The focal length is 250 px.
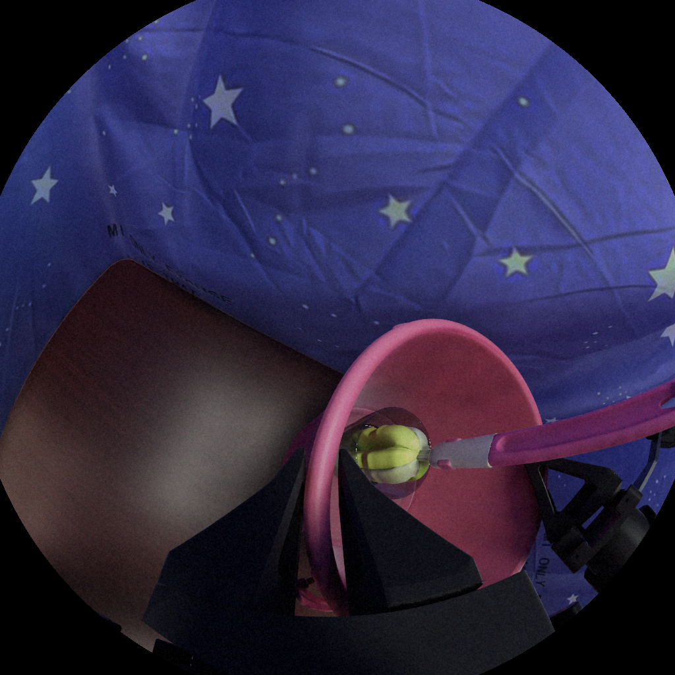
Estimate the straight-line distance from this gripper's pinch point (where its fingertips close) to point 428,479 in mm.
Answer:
214

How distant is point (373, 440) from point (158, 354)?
292 millimetres

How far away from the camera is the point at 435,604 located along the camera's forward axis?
2.2 cm

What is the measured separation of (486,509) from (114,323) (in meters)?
0.51

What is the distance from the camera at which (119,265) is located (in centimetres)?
30.4

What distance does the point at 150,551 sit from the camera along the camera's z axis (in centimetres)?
16.0

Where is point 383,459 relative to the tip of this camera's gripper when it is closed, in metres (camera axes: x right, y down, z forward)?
(0.042, 0.040, 0.074)

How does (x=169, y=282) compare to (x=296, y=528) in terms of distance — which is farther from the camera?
(x=169, y=282)

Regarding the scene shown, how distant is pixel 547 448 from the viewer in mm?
80

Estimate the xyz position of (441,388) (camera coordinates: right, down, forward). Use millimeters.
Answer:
(95, 47, 213)

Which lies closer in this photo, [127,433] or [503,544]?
[503,544]

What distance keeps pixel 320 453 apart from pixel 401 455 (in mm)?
107

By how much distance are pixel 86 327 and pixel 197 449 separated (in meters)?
0.25

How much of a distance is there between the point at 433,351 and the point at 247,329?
27.1 cm

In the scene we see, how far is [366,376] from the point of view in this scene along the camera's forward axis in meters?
0.11

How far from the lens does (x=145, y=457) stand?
0.713ft

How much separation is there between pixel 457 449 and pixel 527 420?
0.09 meters

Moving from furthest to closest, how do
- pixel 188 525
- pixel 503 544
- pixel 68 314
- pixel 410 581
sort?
pixel 68 314, pixel 188 525, pixel 503 544, pixel 410 581

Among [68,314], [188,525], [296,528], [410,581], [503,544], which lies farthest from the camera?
[68,314]

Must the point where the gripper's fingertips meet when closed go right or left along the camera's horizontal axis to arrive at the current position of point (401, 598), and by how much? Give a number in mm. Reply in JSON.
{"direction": "right", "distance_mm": 17}

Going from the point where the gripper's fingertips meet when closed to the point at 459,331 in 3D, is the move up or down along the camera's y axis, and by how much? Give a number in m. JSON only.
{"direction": "up", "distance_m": 0.057}

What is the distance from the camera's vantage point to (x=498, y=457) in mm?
104

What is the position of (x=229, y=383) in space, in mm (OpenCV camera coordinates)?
(-142, 60, 308)

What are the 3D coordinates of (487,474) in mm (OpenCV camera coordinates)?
(144, 132, 187)

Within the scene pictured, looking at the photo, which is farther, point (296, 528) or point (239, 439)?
point (239, 439)

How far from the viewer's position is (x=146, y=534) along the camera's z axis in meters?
0.17

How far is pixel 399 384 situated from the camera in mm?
221
